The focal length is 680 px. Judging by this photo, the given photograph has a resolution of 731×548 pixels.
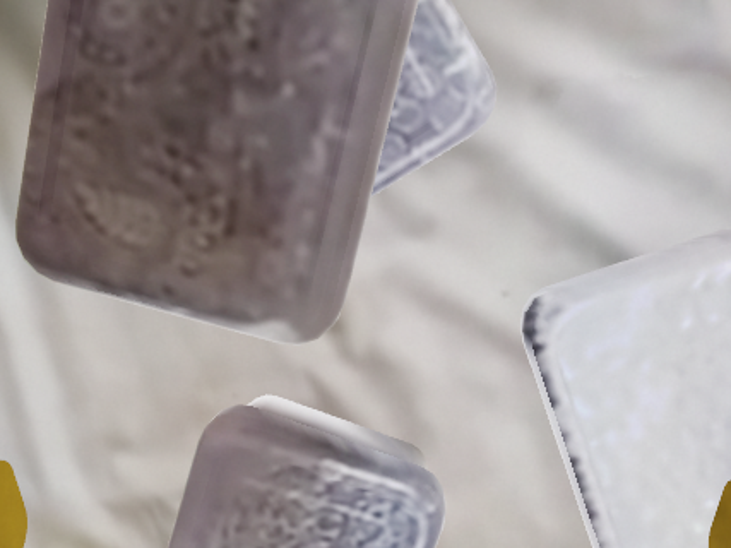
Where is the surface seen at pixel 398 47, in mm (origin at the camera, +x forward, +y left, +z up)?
(165, -8, 55)

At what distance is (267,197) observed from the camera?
0.174 m

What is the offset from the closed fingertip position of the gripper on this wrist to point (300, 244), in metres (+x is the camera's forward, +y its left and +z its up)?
(0.082, 0.017, 0.038)

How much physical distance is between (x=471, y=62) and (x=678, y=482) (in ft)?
0.492

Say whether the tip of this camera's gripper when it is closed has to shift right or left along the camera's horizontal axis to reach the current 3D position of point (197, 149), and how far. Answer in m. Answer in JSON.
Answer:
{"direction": "left", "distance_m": 0.043}

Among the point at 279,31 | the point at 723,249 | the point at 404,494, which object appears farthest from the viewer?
the point at 404,494

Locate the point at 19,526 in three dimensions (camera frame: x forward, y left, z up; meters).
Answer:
(0.095, 0.049, -0.036)

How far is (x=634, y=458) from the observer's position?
0.729 feet

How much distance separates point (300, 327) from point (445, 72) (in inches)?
3.66

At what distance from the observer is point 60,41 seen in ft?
0.562

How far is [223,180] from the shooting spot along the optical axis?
175 mm

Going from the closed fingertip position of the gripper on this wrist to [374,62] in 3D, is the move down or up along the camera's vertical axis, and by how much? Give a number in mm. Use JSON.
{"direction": "up", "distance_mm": 81}

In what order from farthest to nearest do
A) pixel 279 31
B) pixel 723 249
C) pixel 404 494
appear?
pixel 404 494 → pixel 723 249 → pixel 279 31

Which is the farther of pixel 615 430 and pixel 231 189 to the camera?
pixel 615 430

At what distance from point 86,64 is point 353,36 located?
7.0 centimetres

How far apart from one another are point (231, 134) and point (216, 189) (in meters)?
0.015

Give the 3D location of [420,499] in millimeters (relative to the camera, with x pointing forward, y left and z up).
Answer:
(229, -18, -76)

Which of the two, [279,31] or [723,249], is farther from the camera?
[723,249]

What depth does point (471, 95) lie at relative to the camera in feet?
0.682

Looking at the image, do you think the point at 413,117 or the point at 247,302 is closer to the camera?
the point at 247,302

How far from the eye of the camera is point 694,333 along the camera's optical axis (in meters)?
0.214

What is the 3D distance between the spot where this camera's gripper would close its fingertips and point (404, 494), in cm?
14.3

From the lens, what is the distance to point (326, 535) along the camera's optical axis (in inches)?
9.34

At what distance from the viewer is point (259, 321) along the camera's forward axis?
0.177 m

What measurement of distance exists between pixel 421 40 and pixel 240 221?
0.274 feet

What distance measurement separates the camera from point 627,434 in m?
0.221
